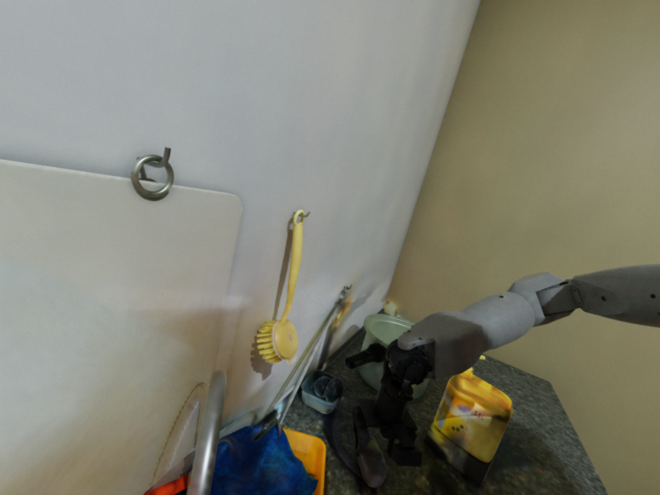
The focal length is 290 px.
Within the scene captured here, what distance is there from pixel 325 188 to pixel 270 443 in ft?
1.582

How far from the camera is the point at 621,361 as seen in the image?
1121 mm

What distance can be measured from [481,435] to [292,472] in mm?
406

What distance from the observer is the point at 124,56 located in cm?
21.6

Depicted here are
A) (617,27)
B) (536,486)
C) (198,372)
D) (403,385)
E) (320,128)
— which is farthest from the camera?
(617,27)

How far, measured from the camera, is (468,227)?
1324mm

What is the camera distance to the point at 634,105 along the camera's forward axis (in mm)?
1066

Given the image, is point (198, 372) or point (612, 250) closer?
point (198, 372)

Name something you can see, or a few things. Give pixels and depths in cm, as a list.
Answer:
- long thin metal rod (279, 428): 54.7 cm
- grey plastic dish (316, 400): 70.3 cm
- yellow scrub brush (285, 333): 48.8 cm
- metal tap (210, 443): 24.2 cm

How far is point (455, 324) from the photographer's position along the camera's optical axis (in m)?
0.570

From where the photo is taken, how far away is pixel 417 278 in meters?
1.431

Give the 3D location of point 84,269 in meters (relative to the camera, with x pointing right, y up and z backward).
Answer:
(-0.181, -0.016, -0.214)

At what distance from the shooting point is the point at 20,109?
17.9 centimetres

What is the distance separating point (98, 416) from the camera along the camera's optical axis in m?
0.256

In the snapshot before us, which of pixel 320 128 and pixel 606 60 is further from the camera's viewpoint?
pixel 606 60

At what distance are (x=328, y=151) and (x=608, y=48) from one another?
131.7 cm

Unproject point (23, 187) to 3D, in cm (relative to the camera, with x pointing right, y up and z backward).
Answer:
(-18.1, 3.6, -17.2)

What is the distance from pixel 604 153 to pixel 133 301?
60.67 inches
